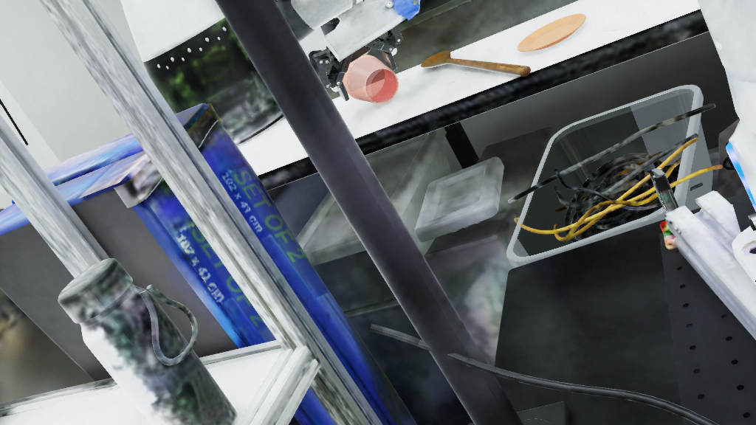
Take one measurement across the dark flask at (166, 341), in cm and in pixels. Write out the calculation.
Actual size ~ 10.5 cm
Endpoints: (116, 382), (195, 318)
Size in pixels = sqrt((195 - 116)**2 + (382 - 318)**2) = 102 px
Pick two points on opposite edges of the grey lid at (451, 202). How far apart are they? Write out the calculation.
Actual size ~ 15.1 cm
Endpoints: (418, 216), (501, 183)
Size in pixels = sqrt((501 - 418)**2 + (216 - 183)**2) = 89 px
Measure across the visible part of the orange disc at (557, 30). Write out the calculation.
Actual size ~ 10.0 cm
Endpoints: (518, 50), (586, 16)
Size in pixels = sqrt((586 - 518)**2 + (50 - 16)**2) = 76 px
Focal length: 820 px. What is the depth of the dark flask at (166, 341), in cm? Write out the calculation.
Depth = focal length * actual size / size in pixels = 820 * 10.5 / 102 = 84.4 cm
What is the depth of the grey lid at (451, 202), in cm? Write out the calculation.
Depth = focal length * actual size / size in pixels = 820 * 15.1 / 89 = 139.1 cm
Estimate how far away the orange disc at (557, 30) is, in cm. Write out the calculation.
Depth = focal length * actual size / size in pixels = 820 * 10.0 / 76 = 107.9 cm
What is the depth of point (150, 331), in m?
0.87
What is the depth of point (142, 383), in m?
0.88
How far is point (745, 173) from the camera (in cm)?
53.5
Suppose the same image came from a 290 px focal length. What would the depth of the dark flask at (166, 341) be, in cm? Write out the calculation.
Depth = focal length * actual size / size in pixels = 290 * 10.5 / 102 = 29.9 cm
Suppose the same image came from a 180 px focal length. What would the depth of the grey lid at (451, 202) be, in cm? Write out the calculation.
Depth = focal length * actual size / size in pixels = 180 * 15.1 / 89 = 30.5 cm
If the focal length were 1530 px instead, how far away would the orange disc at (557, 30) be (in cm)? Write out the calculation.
Depth = focal length * actual size / size in pixels = 1530 * 10.0 / 76 = 201.3 cm
